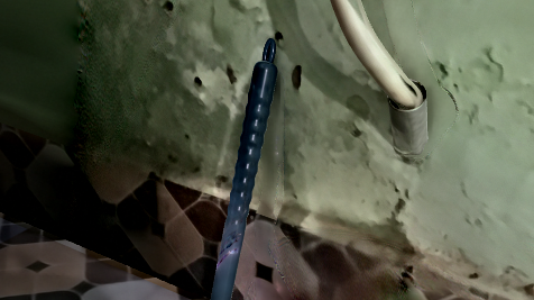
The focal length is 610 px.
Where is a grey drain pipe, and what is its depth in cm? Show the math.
Position in the image: (408, 123)
Edges: (390, 118), (427, 115)
Size in the image = √((427 - 390)² + (118 - 115)²) = 37 px
Actual size ≈ 3.9 cm
Distance from the camera = focal length × actual size / size in the image = 610 × 3.9 / 37 = 64.3 cm
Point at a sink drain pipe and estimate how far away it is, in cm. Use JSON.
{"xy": [361, 38], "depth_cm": 57.9}
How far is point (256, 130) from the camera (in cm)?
73.6
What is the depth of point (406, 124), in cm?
63.9
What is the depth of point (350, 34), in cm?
57.8
